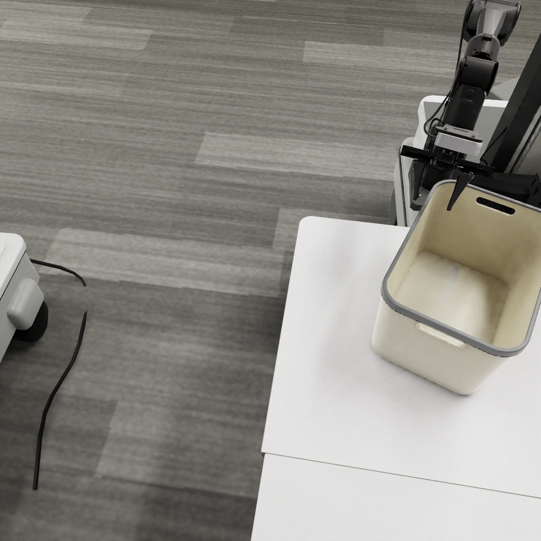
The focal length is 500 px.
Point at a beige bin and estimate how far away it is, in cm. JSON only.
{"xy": [453, 264], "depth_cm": 115.4}
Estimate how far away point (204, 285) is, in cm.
203.1
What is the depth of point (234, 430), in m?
1.671
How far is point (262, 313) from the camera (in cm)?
195.1
